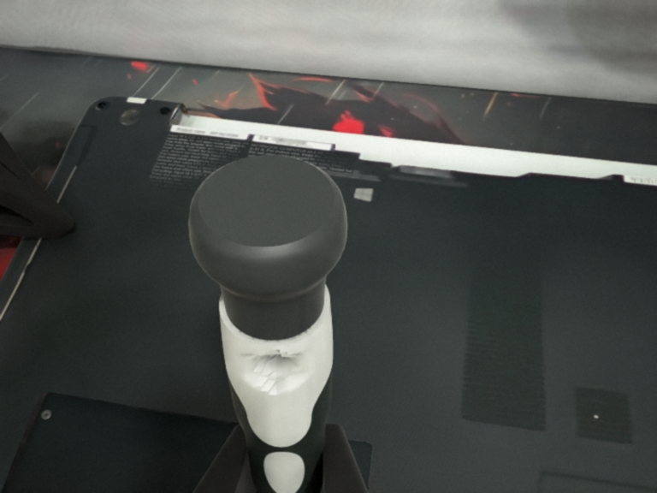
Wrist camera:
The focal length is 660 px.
Check which of point (114,341) and point (204,258) is farther from the camera.

Point (114,341) is more distant.

point (113,415) further than 0.62 m from cam
Reply YES or NO.

NO

Depth reading at point (150,216)?

Somewhere near 0.313 m.

Of point (547,320) and point (440,193), which one is farther from the camera?

Farther: point (440,193)

What's the camera depth reading for point (397,208)?

0.317 m or so.

